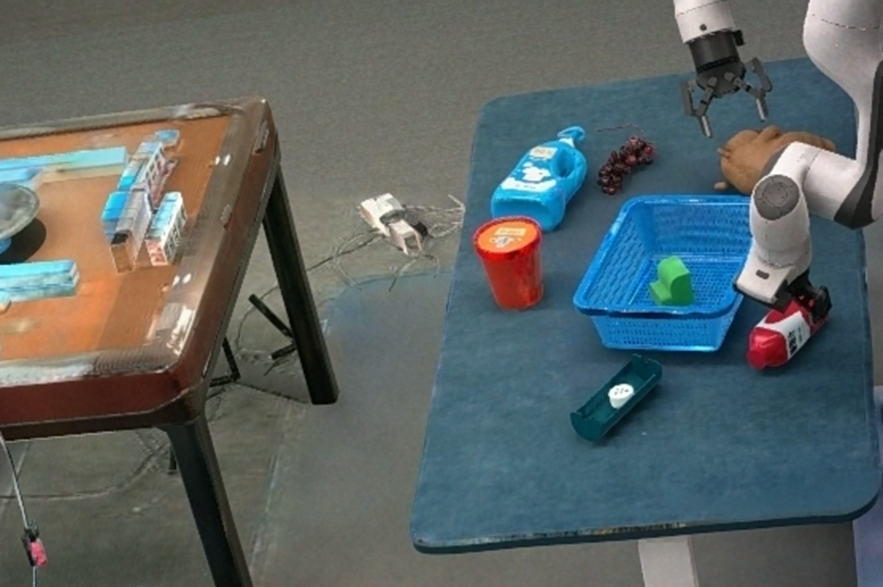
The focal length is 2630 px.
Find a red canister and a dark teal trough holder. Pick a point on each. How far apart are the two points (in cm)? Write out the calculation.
Red canister: at (518, 281), depth ≈ 445.4 cm
Dark teal trough holder: at (602, 410), depth ≈ 418.0 cm
Offset across the image ≈ 24.6 cm
Depth offset = 445.4 - 418.0 = 27.4 cm
Straight-line distance = sqrt(offset across the image^2 + depth offset^2) = sqrt(24.6^2 + 27.4^2) = 36.8 cm
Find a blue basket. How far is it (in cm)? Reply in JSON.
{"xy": [615, 276], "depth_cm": 440.7}
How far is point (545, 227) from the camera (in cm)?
467.5
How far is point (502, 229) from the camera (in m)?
4.486
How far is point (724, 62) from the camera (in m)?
4.337
